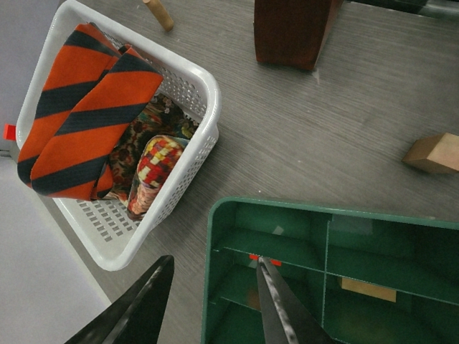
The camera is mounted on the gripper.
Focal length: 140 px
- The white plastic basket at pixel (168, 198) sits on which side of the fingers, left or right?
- Left.
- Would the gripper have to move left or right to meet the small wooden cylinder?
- Left.
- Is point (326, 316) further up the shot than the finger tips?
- No.
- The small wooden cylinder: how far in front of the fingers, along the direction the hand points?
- 0.178 meters.
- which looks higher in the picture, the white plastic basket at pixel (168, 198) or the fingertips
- The white plastic basket at pixel (168, 198).
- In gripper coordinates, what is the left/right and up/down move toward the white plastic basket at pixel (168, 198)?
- Left by 0.057 meters, then up by 0.030 meters.
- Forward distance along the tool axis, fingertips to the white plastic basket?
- 0.068 meters.
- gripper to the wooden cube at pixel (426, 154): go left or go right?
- Right.
